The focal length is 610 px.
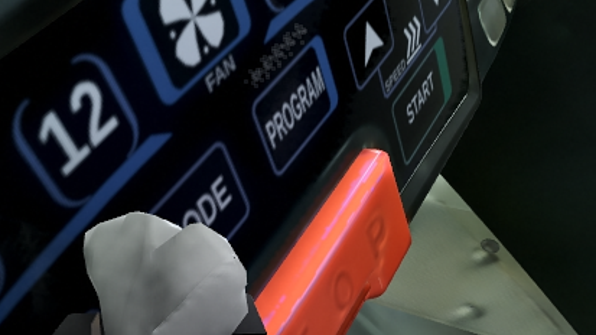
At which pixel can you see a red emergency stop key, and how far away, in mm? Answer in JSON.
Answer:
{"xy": [287, 305], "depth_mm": 162}

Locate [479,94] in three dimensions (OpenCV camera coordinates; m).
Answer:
(0.079, -0.031, 0.290)

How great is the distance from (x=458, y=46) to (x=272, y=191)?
14.1 centimetres

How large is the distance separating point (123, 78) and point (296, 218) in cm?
7.4

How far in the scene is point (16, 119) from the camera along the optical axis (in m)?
0.100

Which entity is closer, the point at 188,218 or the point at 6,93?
the point at 6,93

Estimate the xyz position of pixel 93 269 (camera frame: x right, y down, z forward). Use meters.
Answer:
(-0.030, 0.015, 0.085)

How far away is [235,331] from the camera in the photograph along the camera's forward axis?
3.25 inches

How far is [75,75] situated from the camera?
110mm

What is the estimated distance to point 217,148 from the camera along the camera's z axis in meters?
0.145

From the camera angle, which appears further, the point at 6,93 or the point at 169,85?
the point at 169,85

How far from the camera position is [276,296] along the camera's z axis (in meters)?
0.162

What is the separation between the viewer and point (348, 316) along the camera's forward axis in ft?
0.644

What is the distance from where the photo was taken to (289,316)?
16.2 centimetres

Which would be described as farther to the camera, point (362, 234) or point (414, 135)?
point (414, 135)

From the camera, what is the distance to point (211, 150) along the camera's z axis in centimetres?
14.4

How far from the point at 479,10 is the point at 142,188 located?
0.279 meters

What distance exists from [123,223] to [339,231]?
0.347ft
